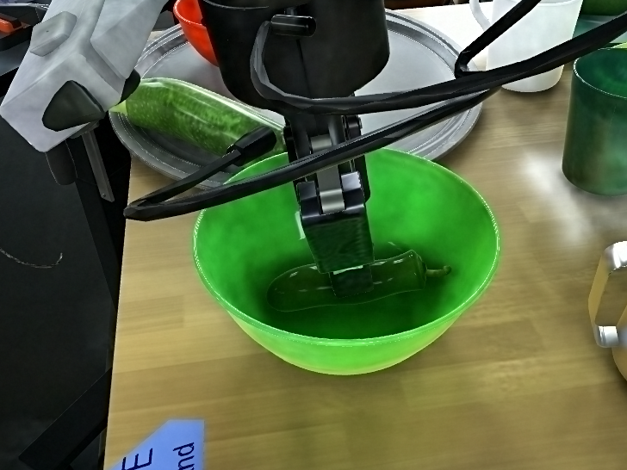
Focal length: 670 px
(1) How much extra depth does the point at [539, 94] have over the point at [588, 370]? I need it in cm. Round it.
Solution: 23
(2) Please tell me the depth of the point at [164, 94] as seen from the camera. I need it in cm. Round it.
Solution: 52
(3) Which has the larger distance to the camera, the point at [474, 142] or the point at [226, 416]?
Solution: point at [474, 142]
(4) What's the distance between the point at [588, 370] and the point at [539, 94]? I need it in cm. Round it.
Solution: 31
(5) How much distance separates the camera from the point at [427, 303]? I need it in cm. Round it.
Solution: 39
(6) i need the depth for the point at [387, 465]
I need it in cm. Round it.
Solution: 32
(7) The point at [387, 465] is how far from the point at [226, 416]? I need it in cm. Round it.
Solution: 9
